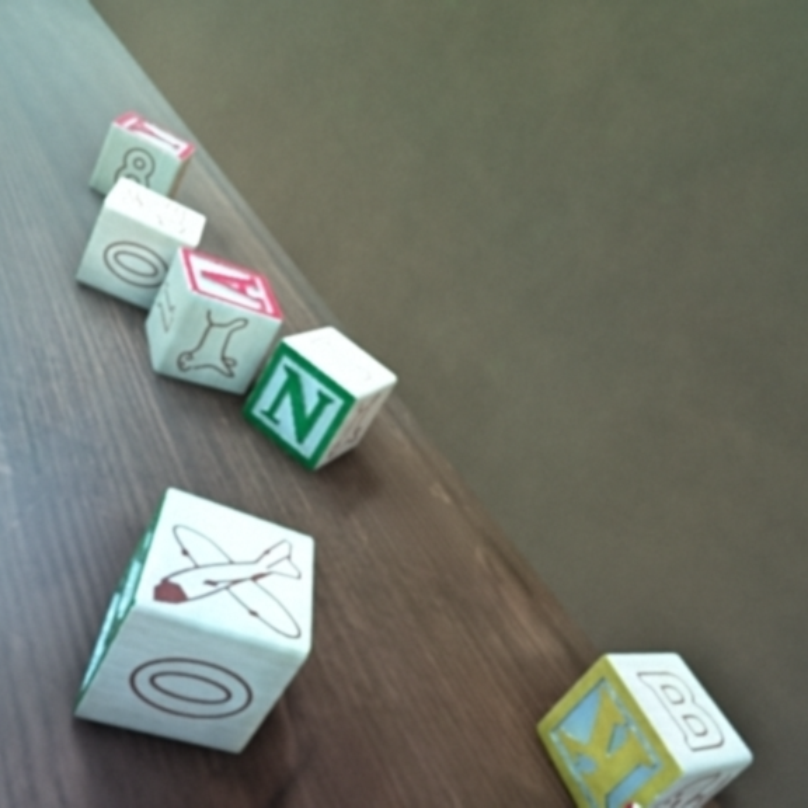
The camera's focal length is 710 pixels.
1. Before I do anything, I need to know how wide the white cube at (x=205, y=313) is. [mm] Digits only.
40
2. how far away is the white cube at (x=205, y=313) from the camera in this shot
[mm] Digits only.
210
